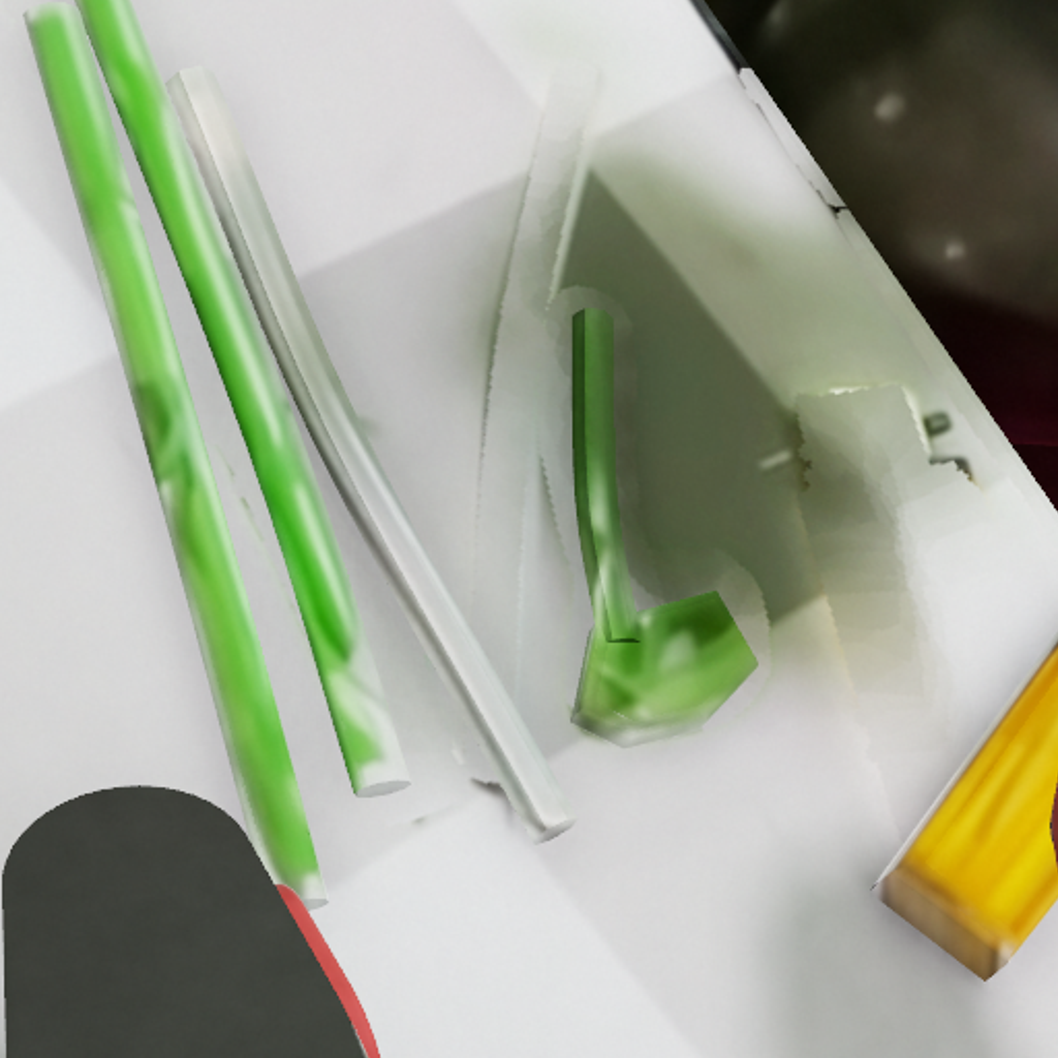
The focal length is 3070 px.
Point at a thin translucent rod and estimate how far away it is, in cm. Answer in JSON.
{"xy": [434, 602], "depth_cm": 42.6}
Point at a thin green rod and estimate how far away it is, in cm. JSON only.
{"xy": [298, 536], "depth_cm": 42.4}
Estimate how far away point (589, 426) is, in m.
0.45
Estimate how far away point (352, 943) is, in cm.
41.0
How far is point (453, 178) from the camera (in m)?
0.47
